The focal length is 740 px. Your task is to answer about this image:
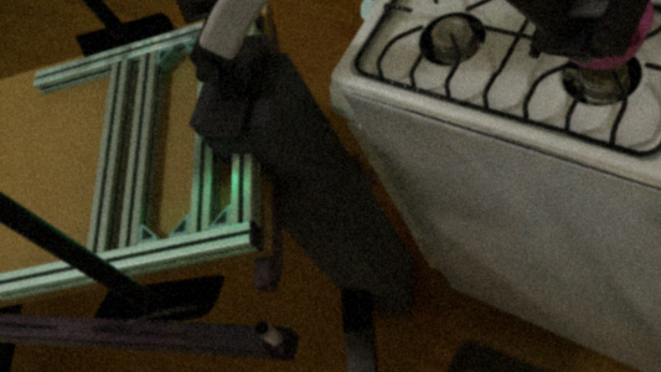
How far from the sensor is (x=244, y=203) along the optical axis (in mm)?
1199

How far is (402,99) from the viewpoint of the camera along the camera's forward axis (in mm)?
1083

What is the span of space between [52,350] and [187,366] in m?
0.49

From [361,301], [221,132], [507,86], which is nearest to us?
[507,86]

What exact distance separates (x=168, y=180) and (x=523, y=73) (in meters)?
0.65

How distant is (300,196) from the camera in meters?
1.36

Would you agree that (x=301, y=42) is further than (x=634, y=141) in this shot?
Yes

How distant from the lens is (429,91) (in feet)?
3.51

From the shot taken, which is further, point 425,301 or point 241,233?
point 425,301

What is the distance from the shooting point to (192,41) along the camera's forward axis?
4.679 ft

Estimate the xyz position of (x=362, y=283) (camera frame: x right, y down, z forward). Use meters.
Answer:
(0.076, 0.230, 1.754)

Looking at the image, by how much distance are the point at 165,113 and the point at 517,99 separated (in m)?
0.69

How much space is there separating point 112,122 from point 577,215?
0.85 meters

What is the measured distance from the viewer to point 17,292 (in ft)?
4.23

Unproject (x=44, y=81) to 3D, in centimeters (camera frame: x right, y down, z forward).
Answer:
(-59.7, -21.8, 151.9)

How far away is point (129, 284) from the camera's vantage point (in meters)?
1.12

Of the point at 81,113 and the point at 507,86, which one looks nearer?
the point at 507,86

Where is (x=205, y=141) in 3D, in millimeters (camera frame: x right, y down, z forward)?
(-212, -74, 1241)

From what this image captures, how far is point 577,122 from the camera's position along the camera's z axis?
998 mm

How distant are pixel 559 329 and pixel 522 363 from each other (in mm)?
124

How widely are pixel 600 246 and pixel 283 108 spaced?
21.47 inches

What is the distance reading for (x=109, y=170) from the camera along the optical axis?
1.34 meters

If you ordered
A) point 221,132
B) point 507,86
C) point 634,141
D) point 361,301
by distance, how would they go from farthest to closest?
point 361,301
point 221,132
point 507,86
point 634,141
